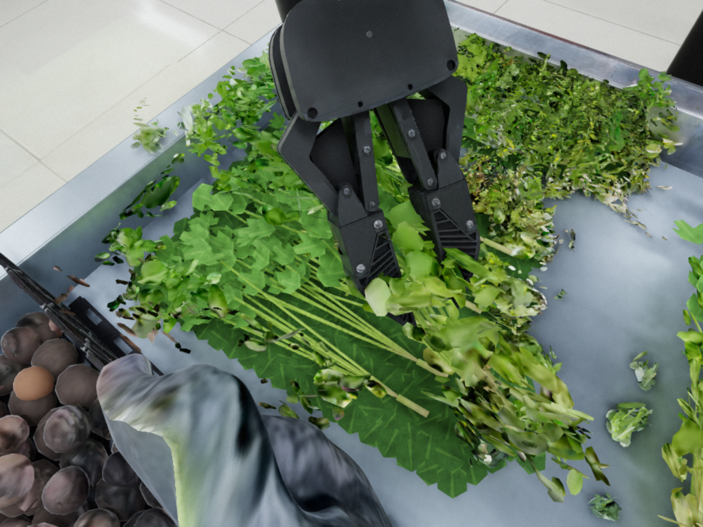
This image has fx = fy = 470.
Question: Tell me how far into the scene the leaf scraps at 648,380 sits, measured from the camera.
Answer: Roughly 0.342 m

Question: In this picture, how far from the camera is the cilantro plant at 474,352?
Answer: Roughly 0.221 m

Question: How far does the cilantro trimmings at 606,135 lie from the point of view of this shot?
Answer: Roughly 0.411 m

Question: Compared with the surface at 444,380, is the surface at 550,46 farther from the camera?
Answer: Yep

